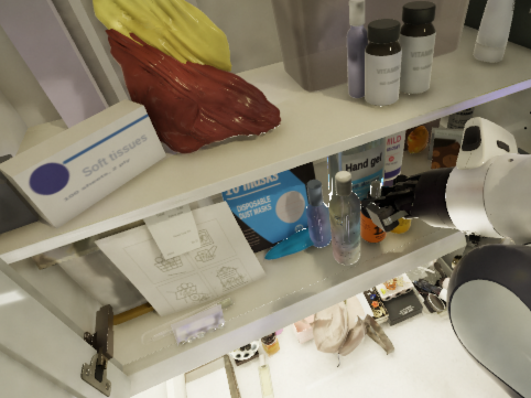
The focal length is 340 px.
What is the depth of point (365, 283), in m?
0.580
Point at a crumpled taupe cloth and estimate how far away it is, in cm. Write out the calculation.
Position in the image: (344, 339)
Opposite edges: (317, 350), (376, 322)
Size in pixels = sqrt((376 - 317)^2 + (350 - 322)^2) = 65 px
True size ≈ 18.3 cm
Distance = focal length * true size / size in pixels = 340 * 18.3 / 65 = 95.7 cm
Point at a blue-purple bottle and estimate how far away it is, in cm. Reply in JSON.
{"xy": [316, 222], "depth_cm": 55.6}
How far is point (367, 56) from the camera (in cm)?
42.4
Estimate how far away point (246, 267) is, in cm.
54.3
